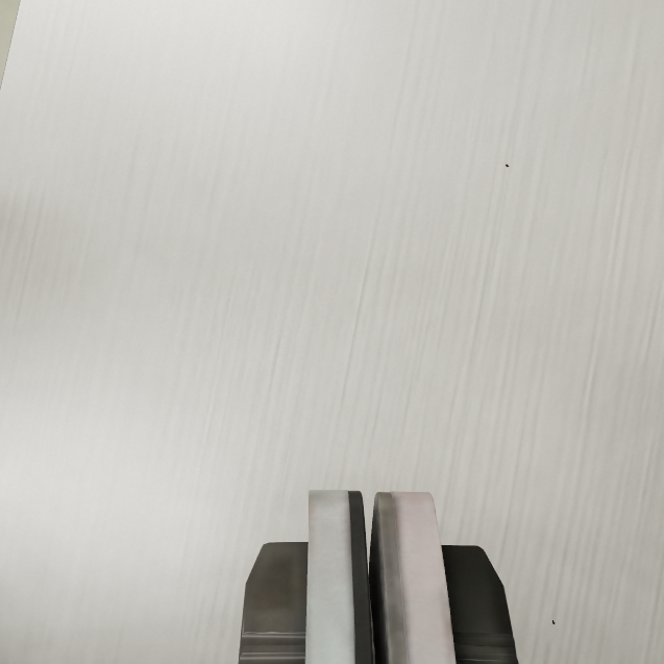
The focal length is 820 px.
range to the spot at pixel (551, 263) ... 0.279 m
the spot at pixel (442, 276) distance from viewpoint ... 0.278 m
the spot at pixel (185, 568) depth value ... 0.269 m
